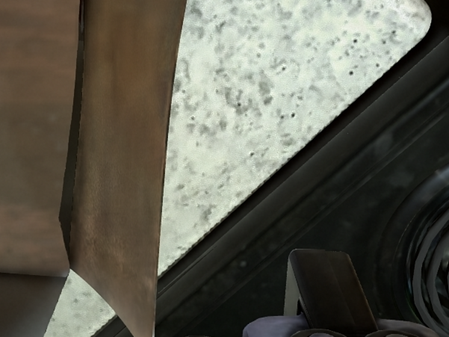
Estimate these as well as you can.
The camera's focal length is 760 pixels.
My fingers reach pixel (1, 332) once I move 3.4 inches left, 1.7 inches down and 2.2 inches forward.
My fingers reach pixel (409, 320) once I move 5.0 inches right, 7.6 inches down and 12.9 inches forward.
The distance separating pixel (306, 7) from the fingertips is 13.5 inches.
